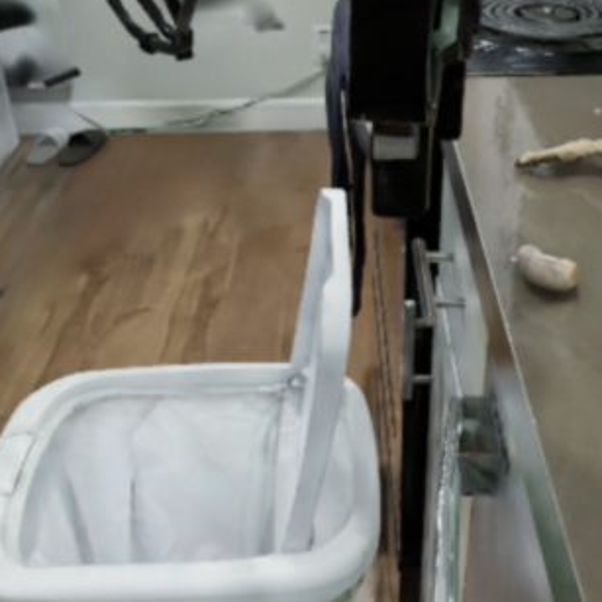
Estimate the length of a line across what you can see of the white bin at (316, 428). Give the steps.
Real span ~ 31.4 cm
Edge pixels: (286, 552), (347, 198)
Apparent span = sqrt((347 - 286)**2 + (552 - 198)**2) = 359 px
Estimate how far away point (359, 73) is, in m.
0.285
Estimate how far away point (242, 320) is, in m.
2.082
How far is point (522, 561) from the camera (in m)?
0.462
